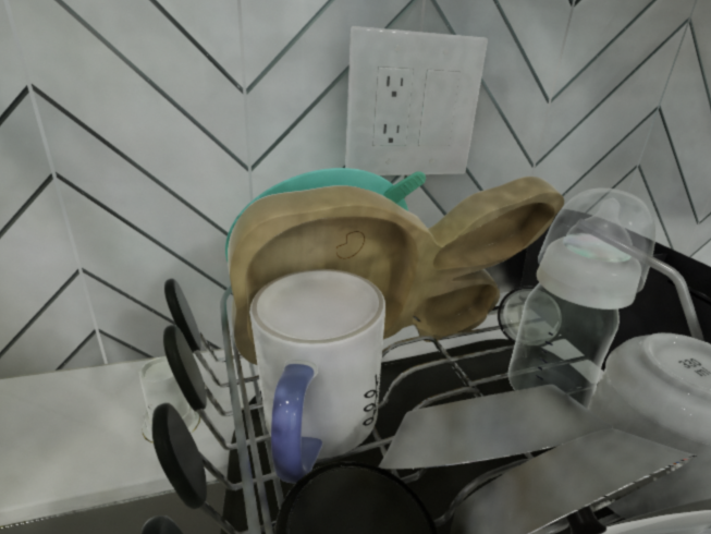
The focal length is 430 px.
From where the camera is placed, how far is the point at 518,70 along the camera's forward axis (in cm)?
41.5

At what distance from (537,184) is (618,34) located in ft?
0.816

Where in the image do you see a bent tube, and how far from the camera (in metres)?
[682,282], 0.256 metres

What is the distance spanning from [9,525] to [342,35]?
44.2 cm

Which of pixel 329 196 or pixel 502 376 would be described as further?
pixel 502 376

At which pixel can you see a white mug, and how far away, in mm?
(339, 388), 248 mm

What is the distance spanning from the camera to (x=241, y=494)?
0.999 feet

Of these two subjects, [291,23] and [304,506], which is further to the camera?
[291,23]

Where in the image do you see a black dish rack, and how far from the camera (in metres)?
(257, 522), 0.172 metres

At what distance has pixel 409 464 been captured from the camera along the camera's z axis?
8.27 inches

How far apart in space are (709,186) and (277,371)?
624 mm

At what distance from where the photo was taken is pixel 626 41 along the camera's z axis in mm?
433

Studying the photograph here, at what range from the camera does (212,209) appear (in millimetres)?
395

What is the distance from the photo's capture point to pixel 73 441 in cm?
35.0

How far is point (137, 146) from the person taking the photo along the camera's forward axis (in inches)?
14.01

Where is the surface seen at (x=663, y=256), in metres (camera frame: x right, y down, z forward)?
(0.255, -0.008, 0.348)

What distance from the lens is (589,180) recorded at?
0.499 meters

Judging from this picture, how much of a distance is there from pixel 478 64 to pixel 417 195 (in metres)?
0.132

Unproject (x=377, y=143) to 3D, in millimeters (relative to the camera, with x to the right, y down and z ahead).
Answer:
(21, -114, 401)

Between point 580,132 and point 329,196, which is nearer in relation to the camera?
point 329,196
